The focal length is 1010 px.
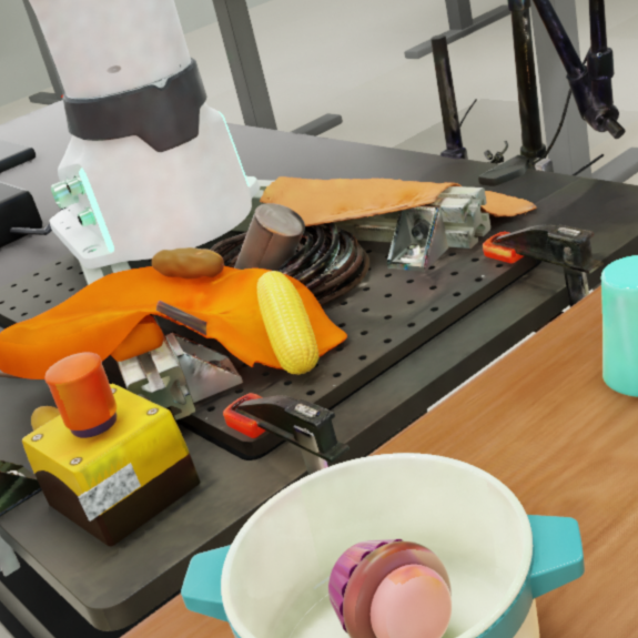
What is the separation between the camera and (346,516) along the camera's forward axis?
0.47 meters

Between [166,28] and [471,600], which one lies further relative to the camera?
[166,28]

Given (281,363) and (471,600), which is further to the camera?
(281,363)

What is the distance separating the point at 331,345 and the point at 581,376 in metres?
0.21

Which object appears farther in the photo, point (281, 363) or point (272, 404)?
point (281, 363)

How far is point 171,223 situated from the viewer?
863mm

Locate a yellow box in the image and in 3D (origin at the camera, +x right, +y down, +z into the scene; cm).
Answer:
(138, 461), at (-11.1, 8.7, 62.1)

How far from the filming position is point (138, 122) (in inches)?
32.56

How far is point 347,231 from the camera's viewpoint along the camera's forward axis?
875 millimetres

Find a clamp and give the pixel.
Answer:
(560,238)

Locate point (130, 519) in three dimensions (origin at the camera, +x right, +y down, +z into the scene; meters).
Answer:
(-0.116, 0.124, 0.624)

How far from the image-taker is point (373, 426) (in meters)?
0.67

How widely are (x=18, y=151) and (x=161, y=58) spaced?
68.2 centimetres

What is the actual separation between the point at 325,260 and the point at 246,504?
24.8cm

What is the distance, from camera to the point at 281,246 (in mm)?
810

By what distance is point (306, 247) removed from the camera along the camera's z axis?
2.731 feet

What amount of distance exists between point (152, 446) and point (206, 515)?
5.4 centimetres

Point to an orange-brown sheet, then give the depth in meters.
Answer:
(348,196), 0.874 meters

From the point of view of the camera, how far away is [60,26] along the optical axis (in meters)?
0.80

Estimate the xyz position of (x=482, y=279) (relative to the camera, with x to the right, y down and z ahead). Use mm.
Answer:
(127, -31, 789)
